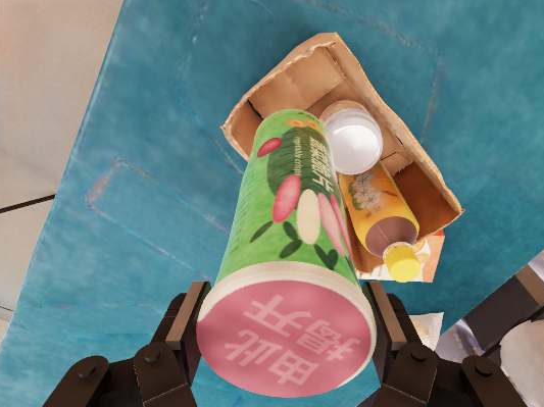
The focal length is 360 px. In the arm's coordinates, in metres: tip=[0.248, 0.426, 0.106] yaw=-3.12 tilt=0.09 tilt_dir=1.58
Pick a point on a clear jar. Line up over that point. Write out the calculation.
Clear jar: at (335, 106)
Spot straight below the gripper: (288, 154)
Offset right in the picture ≈ 0.055 m
Offset up in the picture ≈ 0.008 m
Picture right, in the arm's axes = (cos(yaw), sin(yaw)) = (cos(-3.12), sin(-3.12)) = (-1.000, -0.022)
Picture up, in the arm's axes = (-sin(yaw), cos(yaw)) = (0.022, -1.000)
Move = offset right · picture right + offset up · picture up = 0.055 · (-1.000, -0.022) + 0.008 · (0.022, -1.000) = (-0.055, -0.009) m
New position = tip + move = (0.248, 0.426) + (-0.055, -0.009) = (0.193, 0.417) m
Length of the move = √((-0.055)² + (-0.009)²) = 0.056 m
Already lined up (within 0.02 m)? 0.056 ≥ 0.02, so no
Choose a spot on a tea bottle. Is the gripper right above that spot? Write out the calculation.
Tea bottle: at (387, 207)
Spot straight below the gripper: (288, 154)
Offset right in the picture ≈ 0.102 m
Offset up in the picture ≈ -0.068 m
Picture right, in the arm's axes = (cos(yaw), sin(yaw)) = (cos(-3.12), sin(-3.12)) = (-1.000, -0.022)
Picture up, in the arm's axes = (-sin(yaw), cos(yaw)) = (0.022, -1.000)
Move = offset right · picture right + offset up · picture up = 0.102 · (-1.000, -0.022) + (-0.068) · (0.022, -1.000) = (-0.103, 0.066) m
New position = tip + move = (0.248, 0.426) + (-0.103, 0.066) = (0.145, 0.492) m
Length of the move = √((-0.103)² + 0.066²) = 0.122 m
Lined up (within 0.02 m)? 0.122 ≥ 0.02, so no
